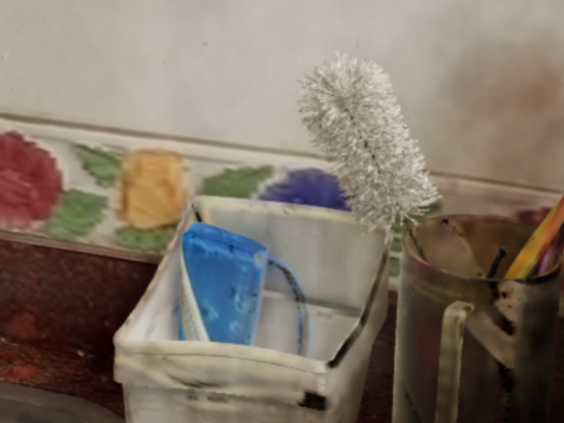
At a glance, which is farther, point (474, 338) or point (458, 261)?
point (458, 261)

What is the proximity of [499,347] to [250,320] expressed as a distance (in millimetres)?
169

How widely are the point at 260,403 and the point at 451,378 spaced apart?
0.357ft

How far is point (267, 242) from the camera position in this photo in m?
0.926

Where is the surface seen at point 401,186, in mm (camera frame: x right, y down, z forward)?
(66, -14, 824)

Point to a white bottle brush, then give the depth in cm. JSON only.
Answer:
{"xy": [392, 181], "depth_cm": 83.3}

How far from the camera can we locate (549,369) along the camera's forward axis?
0.837 metres

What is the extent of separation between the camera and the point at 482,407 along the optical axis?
822mm

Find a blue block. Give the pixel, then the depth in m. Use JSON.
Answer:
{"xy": [226, 287], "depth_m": 0.905}

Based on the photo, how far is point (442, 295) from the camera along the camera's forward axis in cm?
80.7

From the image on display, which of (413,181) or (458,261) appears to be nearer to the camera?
(413,181)

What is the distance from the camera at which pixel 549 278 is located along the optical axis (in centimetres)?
80.7

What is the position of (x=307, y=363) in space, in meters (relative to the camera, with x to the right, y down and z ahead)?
(0.014, 0.081, 0.792)

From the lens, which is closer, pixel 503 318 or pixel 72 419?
pixel 503 318

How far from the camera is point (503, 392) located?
81.9 centimetres

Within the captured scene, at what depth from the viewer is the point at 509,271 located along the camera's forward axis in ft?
2.797

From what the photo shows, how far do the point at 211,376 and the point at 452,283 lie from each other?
0.140 metres

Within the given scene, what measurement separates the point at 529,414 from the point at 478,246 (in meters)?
0.107

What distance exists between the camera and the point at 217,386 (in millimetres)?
816
